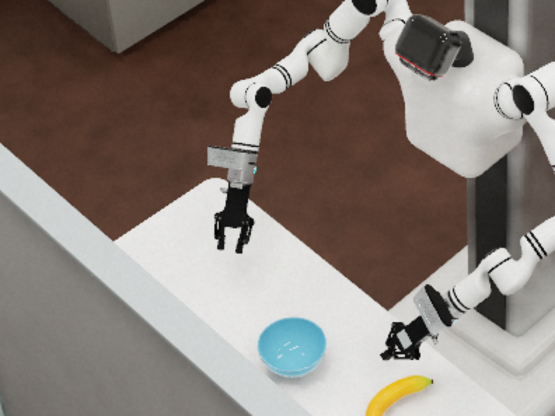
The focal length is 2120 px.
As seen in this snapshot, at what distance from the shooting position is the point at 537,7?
4.32 metres

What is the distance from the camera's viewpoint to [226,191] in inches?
179.92

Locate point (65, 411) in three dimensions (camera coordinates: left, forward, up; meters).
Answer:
(0.448, 4.484, -0.429)

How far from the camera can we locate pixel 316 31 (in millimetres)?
4638

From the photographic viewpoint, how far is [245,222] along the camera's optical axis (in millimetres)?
4532

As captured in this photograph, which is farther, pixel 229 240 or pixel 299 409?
pixel 229 240

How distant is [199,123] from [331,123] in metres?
0.38

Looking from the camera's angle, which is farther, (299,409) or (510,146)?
(510,146)

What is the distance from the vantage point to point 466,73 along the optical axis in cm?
432.9

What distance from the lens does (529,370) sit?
16.506ft

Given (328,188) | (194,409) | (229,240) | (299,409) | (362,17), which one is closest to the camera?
(299,409)

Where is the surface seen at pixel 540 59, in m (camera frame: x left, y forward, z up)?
(-0.552, 4.443, 0.312)

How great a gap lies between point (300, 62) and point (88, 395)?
34.31 inches

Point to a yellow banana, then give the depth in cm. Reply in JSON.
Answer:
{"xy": [373, 411], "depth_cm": 439.2}

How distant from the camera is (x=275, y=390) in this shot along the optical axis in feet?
11.96

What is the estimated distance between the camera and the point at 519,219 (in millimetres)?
4760

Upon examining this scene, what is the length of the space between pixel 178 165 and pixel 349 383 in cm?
165.1

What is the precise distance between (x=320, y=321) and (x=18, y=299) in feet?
2.26

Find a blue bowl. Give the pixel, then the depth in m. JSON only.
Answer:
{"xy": [279, 343], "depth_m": 4.554}
